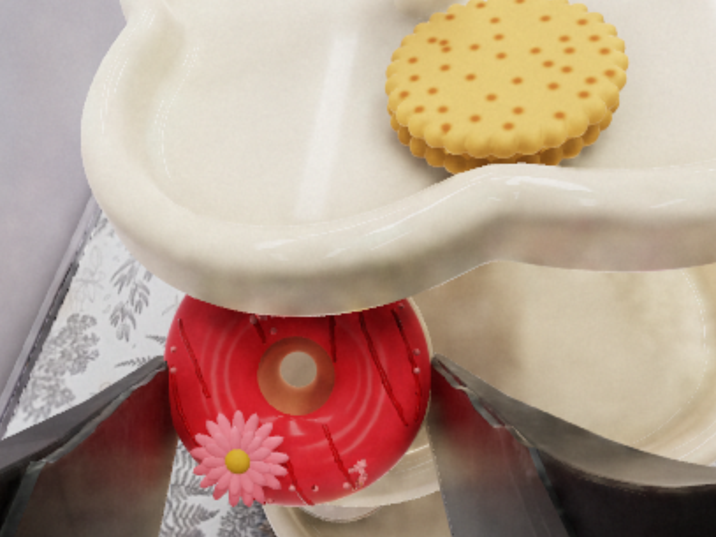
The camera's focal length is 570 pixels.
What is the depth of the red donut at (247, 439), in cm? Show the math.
Actual size ≈ 6.1 cm
Edge pixels: (170, 399), (428, 403)
Size in the image = sqrt((428 - 170)^2 + (403 - 399)^2) = 258 px
Depth = focal length * actual size / size in the image = 570 * 6.1 / 258 = 13.5 cm
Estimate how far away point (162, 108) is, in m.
0.151
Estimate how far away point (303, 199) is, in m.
0.125
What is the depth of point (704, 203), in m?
0.090
